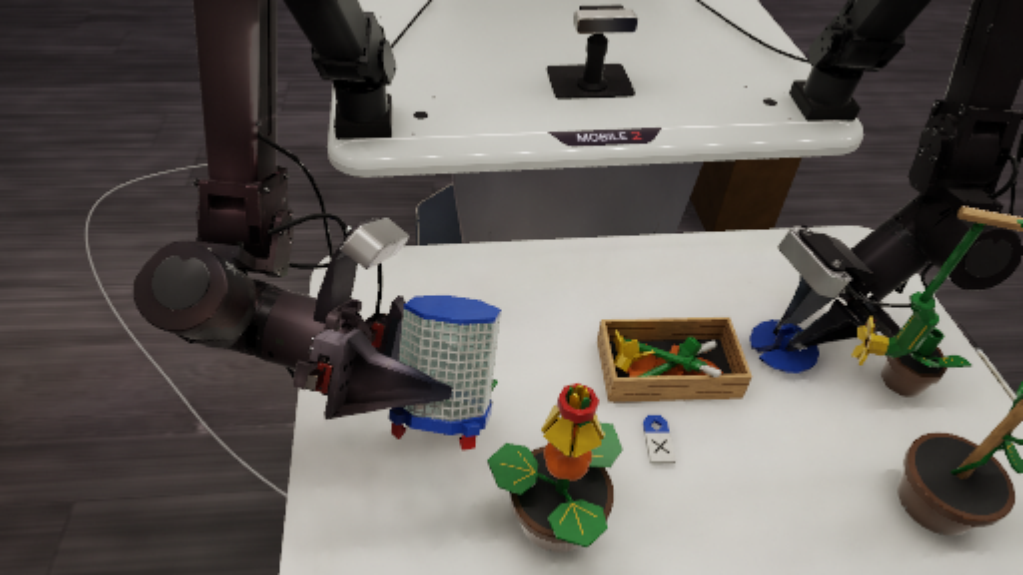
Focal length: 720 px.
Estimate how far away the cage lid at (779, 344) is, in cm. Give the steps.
True size ≈ 7.0 cm
Edge pixels: (750, 335), (816, 357)
Apparent size = sqrt((816 - 750)^2 + (357 - 335)^2) = 70 px
Depth = focal length * true size / apparent size = 720 * 7.0 / 70 = 72.0 cm
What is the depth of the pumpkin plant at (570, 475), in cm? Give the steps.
True size ≈ 10.4 cm
Edge pixels: (517, 516), (619, 439)
Apparent size = sqrt((619 - 517)^2 + (516 - 439)^2) = 128 px
Depth = focal length * true size / apparent size = 720 * 10.4 / 128 = 58.5 cm
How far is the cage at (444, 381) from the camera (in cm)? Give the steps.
True size ≈ 10.6 cm
Edge pixels: (437, 433), (456, 295)
Apparent size = sqrt((456 - 437)^2 + (433 - 295)^2) = 139 px
Depth = focal length * true size / apparent size = 720 * 10.6 / 139 = 54.9 cm
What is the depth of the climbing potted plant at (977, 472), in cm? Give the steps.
True size ≈ 7.8 cm
Edge pixels: (957, 435), (1002, 519)
Apparent size = sqrt((1002 - 957)^2 + (519 - 435)^2) = 95 px
Depth = focal length * true size / apparent size = 720 * 7.8 / 95 = 59.1 cm
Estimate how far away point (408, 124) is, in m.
0.895
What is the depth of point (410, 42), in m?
1.047
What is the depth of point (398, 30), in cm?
107.2
